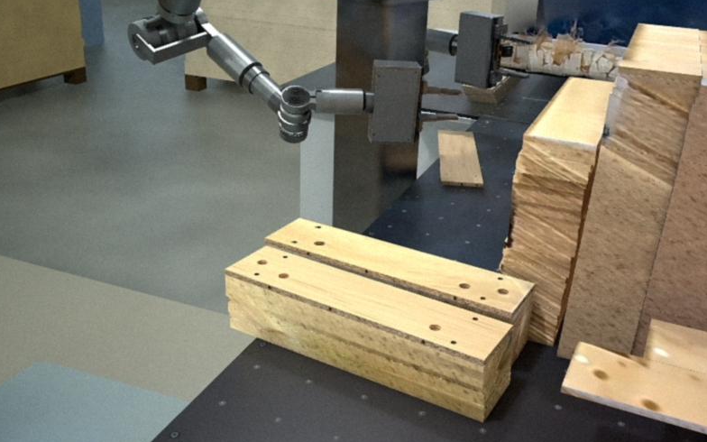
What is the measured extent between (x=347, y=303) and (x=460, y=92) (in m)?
0.61

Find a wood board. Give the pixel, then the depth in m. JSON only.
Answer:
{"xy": [460, 149], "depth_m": 1.809}

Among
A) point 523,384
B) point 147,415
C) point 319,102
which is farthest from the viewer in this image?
point 147,415

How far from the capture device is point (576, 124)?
98.8 cm

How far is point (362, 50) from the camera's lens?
1496 mm

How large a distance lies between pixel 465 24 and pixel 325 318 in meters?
0.86

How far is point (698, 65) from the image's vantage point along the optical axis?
0.89 m

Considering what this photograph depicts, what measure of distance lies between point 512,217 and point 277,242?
33.9cm

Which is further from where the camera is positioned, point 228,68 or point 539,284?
point 228,68

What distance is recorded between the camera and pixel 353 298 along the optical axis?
3.159ft

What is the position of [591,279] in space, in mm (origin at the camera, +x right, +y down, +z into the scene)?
(309, 76, 961)

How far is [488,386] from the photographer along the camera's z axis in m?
0.87

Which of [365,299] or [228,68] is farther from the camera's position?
[228,68]

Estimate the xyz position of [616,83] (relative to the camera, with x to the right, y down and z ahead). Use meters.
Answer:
(0.311, -0.163, 0.870)

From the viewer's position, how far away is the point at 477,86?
159.2 centimetres

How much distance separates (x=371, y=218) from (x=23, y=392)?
1207 mm

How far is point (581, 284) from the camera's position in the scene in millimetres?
969

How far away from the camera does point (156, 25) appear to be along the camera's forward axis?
1431 millimetres
